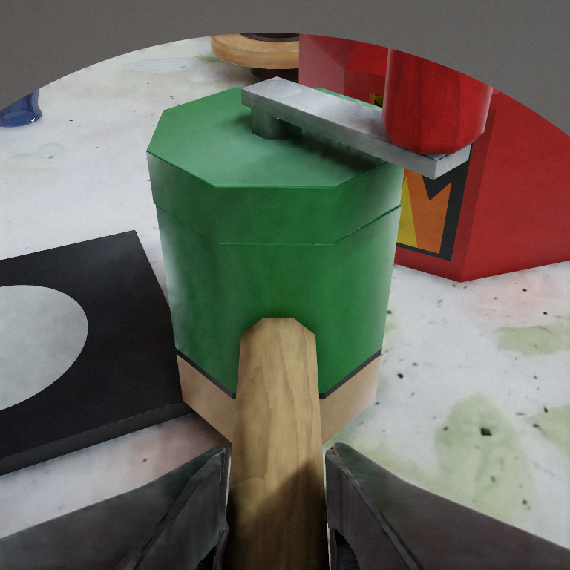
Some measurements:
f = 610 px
Distance the end effector must still advance to come level with the mill lid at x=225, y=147? Approximately 4.4 cm
Vertical offset of the mill lid w.r.t. gripper axis, end-effector frame. 5.8 cm up
How far do I shift left or right to line up with the mill lid? 1.2 cm left
